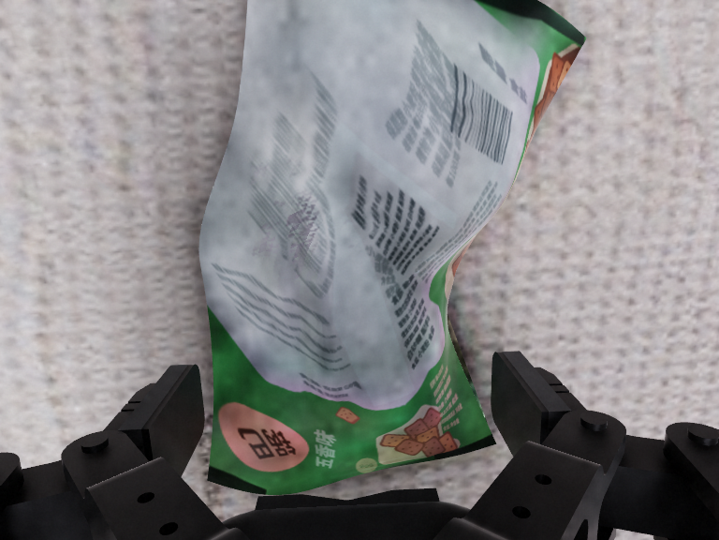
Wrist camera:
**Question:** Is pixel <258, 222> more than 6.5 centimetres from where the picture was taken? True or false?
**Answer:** True

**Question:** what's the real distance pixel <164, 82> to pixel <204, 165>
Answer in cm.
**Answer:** 2.9 centimetres

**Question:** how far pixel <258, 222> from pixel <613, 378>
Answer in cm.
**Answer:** 16.5 centimetres

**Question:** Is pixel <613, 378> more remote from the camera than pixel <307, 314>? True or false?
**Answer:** True

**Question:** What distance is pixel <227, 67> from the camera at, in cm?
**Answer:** 16.9 centimetres

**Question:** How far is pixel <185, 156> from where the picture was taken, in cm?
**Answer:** 17.4 centimetres

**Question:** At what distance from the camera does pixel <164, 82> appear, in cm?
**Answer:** 16.8 centimetres

